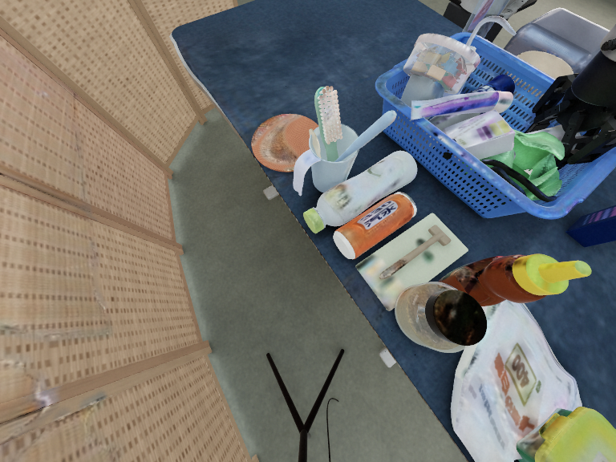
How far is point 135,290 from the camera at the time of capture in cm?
68.0

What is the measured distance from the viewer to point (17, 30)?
1.993 ft

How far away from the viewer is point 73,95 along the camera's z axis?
29.43 inches

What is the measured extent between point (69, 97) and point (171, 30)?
61.7 cm

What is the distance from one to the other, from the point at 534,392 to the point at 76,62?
149.4cm

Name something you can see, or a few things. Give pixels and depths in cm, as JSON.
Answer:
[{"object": "green towel", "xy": [539, 180], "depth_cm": 28.9}, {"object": "clear jar", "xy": [411, 313], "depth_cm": 26.4}, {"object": "blue basket", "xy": [593, 171], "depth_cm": 29.0}, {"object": "orange cylinder", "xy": [363, 232], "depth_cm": 31.1}]

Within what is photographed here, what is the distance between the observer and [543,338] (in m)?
0.277

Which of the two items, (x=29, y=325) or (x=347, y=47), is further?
(x=347, y=47)

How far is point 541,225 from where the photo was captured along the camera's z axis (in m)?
0.373

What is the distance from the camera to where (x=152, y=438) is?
0.501 meters

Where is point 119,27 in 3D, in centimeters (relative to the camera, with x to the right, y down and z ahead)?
(-78.8, -84.8, 84.4)

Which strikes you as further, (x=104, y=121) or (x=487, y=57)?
(x=104, y=121)

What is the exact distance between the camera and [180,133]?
1.272 metres

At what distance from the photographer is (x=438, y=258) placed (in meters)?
0.350

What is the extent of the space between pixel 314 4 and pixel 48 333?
1.103 meters

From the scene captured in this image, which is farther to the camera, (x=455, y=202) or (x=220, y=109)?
(x=220, y=109)

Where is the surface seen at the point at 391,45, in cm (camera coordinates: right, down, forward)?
(23.3, -51.7, 56.3)

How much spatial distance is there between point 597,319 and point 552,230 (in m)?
0.149
